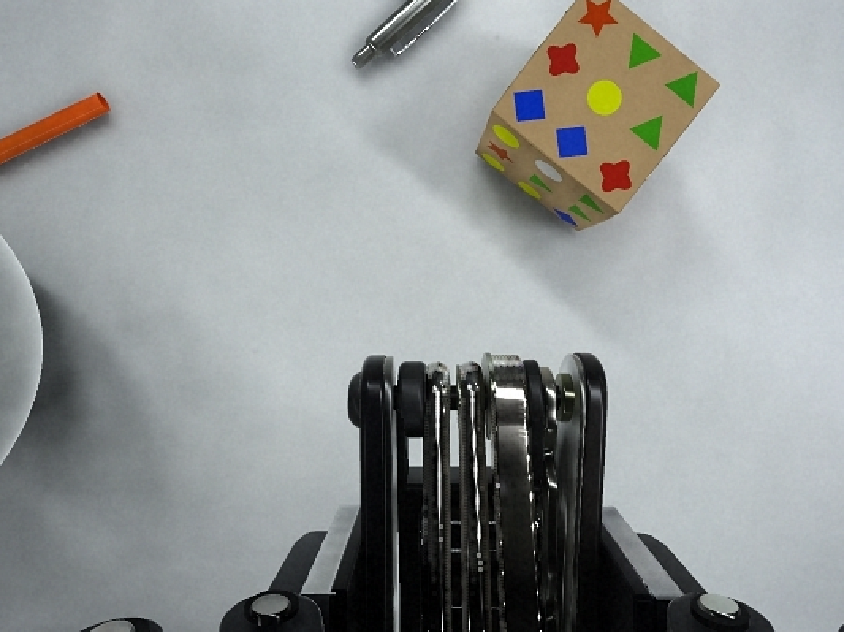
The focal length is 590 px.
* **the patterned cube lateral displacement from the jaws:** right: 5.4 centimetres
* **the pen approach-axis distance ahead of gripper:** 11.7 centimetres
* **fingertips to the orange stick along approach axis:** 11.7 centimetres
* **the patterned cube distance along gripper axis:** 7.2 centimetres
